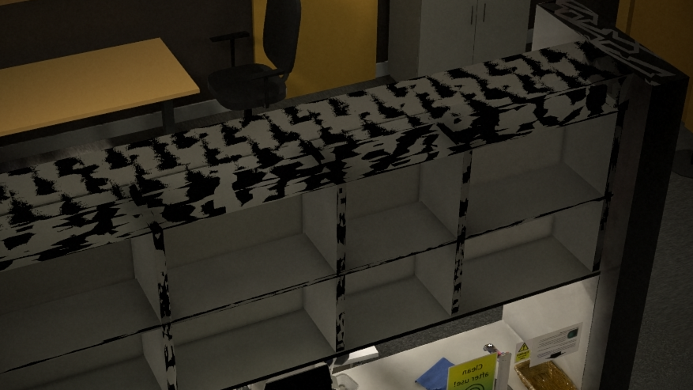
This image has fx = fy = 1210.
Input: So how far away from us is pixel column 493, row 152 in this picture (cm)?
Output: Its depth is about 429 cm.
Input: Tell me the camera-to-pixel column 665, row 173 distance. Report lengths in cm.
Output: 420 cm.
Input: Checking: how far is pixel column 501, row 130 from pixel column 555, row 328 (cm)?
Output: roughly 130 cm
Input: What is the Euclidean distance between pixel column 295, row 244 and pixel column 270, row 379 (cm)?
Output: roughly 52 cm
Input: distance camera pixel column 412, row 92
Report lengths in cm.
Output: Close to 400 cm.
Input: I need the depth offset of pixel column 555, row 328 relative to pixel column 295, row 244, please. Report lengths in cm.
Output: Looks like 88 cm.
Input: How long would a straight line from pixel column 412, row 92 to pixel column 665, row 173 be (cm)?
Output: The distance is about 95 cm.
